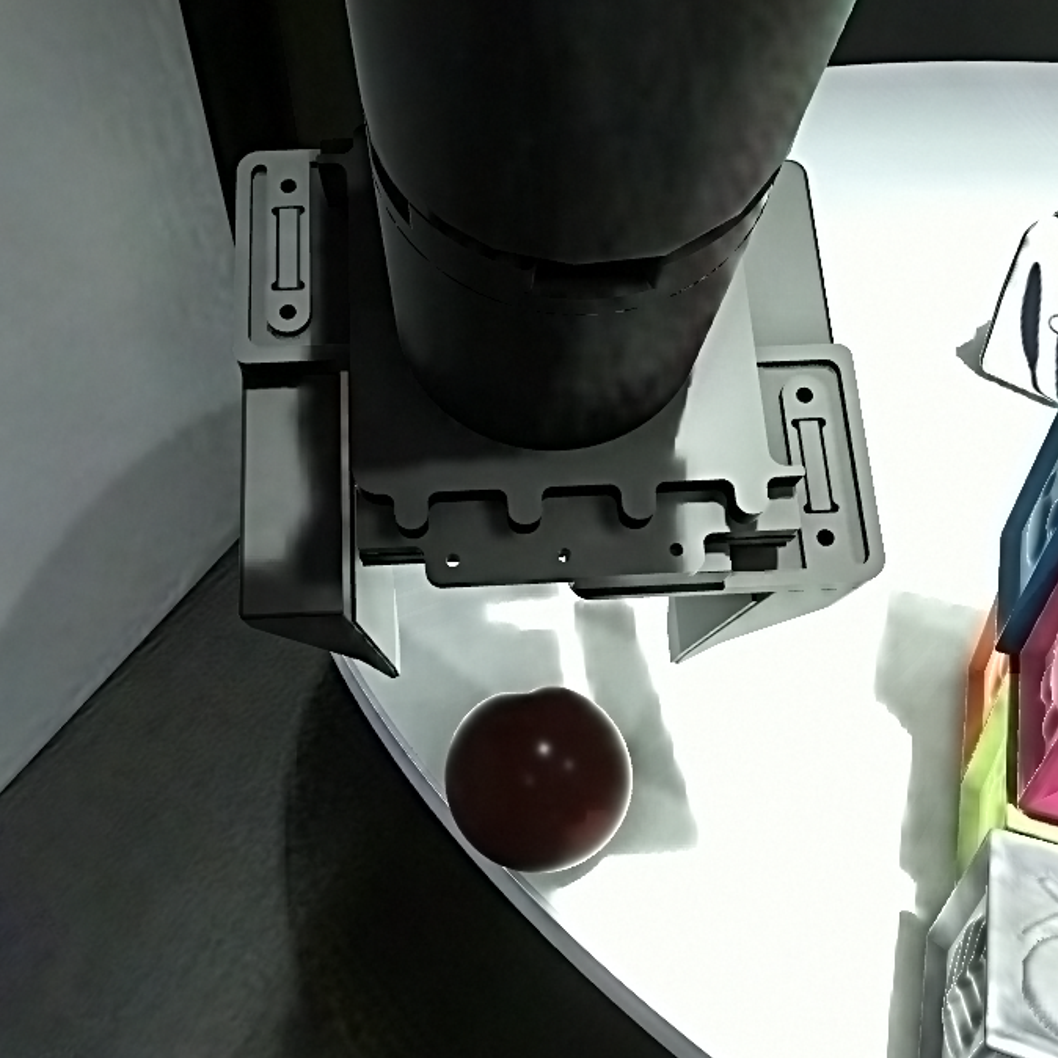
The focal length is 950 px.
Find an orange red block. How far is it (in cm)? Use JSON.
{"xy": [983, 660], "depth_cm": 32.2}
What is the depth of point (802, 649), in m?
0.344
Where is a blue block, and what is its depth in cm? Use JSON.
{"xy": [1050, 518], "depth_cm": 25.6}
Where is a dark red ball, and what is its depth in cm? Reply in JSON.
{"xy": [559, 784], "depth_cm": 25.2}
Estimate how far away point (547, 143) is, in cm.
9.5
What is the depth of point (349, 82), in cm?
132.0
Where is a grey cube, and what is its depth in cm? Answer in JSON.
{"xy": [1036, 1039], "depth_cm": 19.4}
